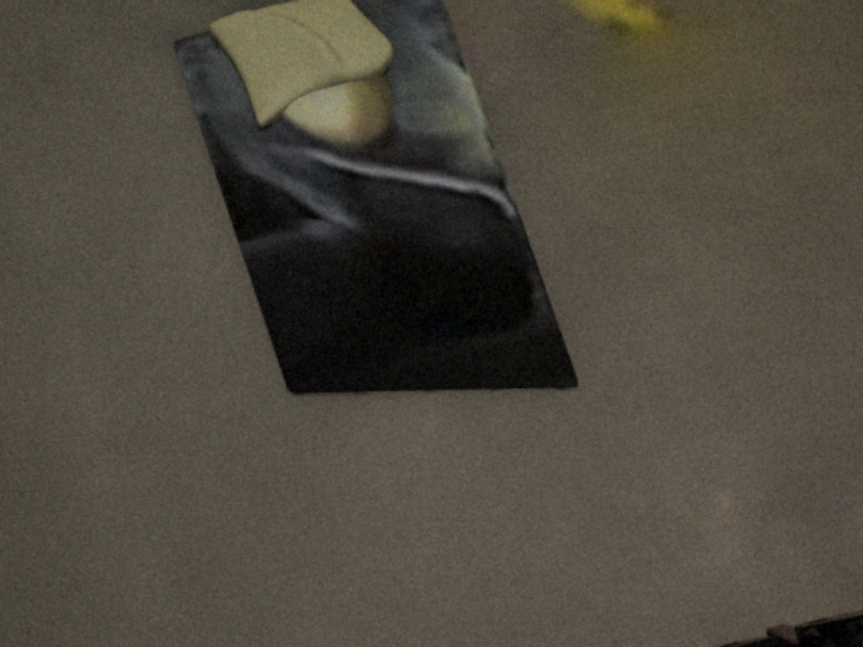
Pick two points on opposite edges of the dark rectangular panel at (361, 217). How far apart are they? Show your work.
True span ≈ 7.2 cm
Edge pixels: (243, 257), (503, 170)
Apparent span = sqrt((503 - 243)^2 + (257 - 170)^2) = 274 px
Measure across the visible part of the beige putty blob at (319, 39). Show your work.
True span ≈ 3.8 cm
Edge pixels: (238, 74), (367, 19)
Apparent span = sqrt((367 - 238)^2 + (74 - 19)^2) = 140 px
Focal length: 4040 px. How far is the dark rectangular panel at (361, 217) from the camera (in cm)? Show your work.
Depth = focal length * true span / apparent span = 4040 * 7.2 / 274 = 106.2 cm
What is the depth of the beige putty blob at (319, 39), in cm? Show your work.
Depth = focal length * true span / apparent span = 4040 * 3.8 / 140 = 109.7 cm
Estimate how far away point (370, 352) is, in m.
1.034
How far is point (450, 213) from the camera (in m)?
1.054
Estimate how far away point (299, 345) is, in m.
1.036
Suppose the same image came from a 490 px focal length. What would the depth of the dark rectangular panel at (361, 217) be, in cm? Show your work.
Depth = focal length * true span / apparent span = 490 * 7.2 / 274 = 12.9 cm
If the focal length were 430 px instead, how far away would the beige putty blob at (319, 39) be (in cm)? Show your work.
Depth = focal length * true span / apparent span = 430 * 3.8 / 140 = 11.7 cm
